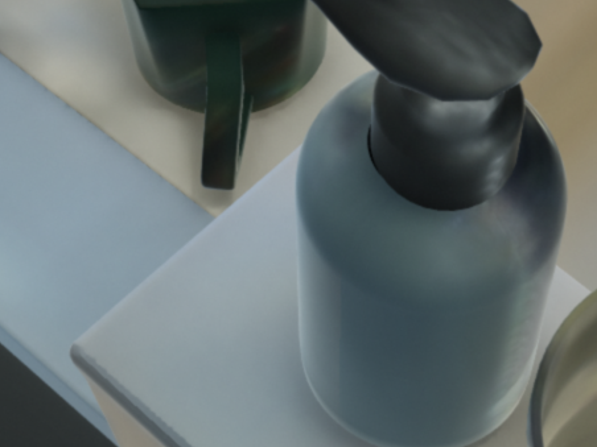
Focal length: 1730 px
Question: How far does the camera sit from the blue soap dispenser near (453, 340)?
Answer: 16.6 inches

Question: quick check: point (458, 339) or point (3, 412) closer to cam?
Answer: point (458, 339)

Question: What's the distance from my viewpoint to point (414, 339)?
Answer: 16.6 inches

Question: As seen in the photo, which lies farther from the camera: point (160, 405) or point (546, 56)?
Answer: point (546, 56)

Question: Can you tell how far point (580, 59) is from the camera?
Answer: 25.1 inches

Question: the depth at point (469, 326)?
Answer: 16.4 inches

